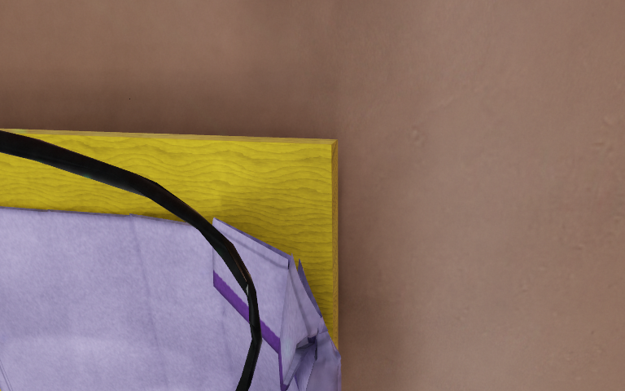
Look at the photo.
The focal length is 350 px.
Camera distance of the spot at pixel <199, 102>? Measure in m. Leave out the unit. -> 0.324
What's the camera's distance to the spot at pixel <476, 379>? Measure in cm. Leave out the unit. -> 33.3
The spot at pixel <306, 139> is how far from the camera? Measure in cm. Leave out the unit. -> 24.5
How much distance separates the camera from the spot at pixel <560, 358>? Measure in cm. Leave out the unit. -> 30.3
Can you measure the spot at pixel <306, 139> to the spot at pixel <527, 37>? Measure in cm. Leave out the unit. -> 16.9
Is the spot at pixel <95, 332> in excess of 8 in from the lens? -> Yes.
